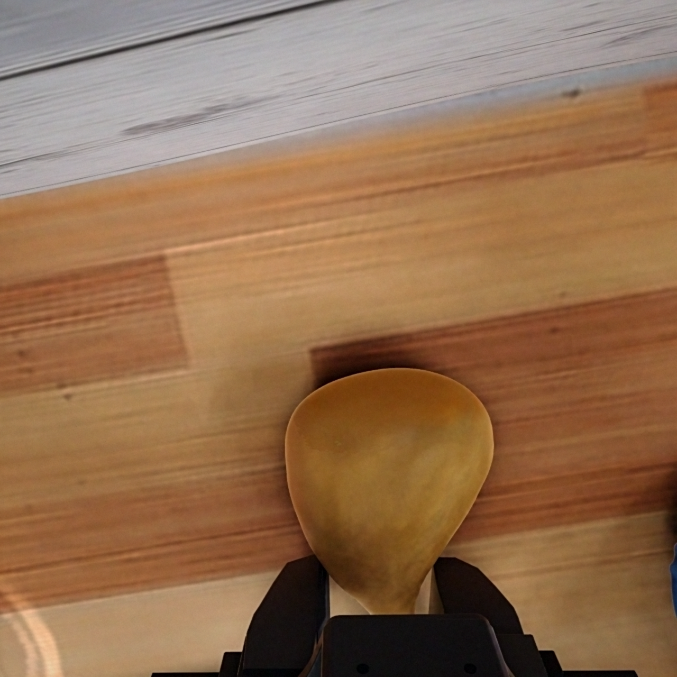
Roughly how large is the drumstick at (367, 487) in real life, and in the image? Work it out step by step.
Physical size ~ 5.1 cm
Edge pixels: (325, 569), (429, 371)
Size in the image = sqrt((429 - 325)**2 + (569 - 371)**2) = 224 px
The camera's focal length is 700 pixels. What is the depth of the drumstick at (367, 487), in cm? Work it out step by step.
Depth = focal length * physical size / size in the image = 700 * 5.1 / 224 = 15.9 cm
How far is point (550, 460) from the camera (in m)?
0.187
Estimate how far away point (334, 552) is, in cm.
15.6
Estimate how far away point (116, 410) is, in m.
0.184
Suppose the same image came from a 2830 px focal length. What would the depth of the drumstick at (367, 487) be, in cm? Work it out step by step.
Depth = focal length * physical size / size in the image = 2830 * 5.1 / 224 = 64.4 cm
